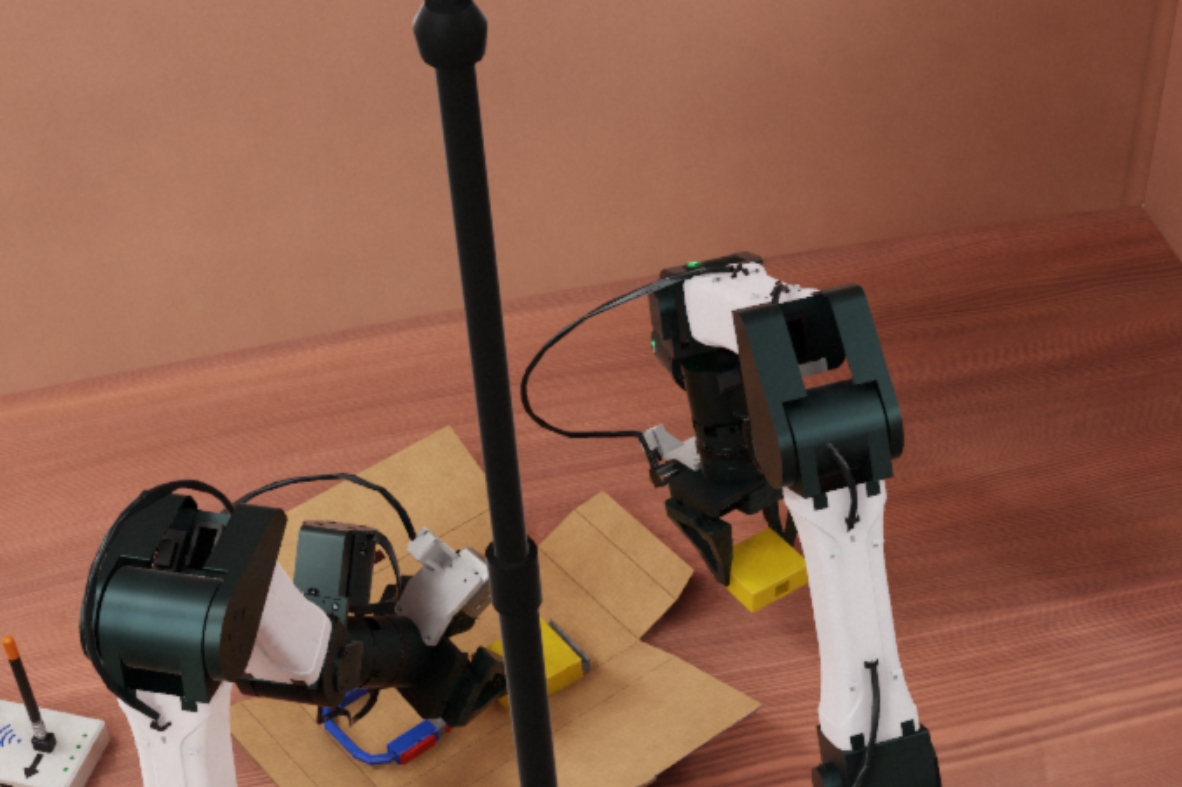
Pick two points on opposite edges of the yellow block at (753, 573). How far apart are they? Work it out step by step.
Actual span: about 6.7 cm
Edges: (726, 588), (796, 551)
Span in the image = sqrt((796 - 726)^2 + (588 - 551)^2) = 79 px
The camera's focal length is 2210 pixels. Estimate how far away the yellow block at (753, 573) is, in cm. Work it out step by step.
Distance = focal length * actual span / span in the image = 2210 * 6.7 / 79 = 187.4 cm
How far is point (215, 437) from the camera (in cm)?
207.0
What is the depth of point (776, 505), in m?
1.881
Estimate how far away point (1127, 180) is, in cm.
229.4
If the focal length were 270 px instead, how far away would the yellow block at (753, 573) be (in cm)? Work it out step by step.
Distance = focal length * actual span / span in the image = 270 * 6.7 / 79 = 22.9 cm
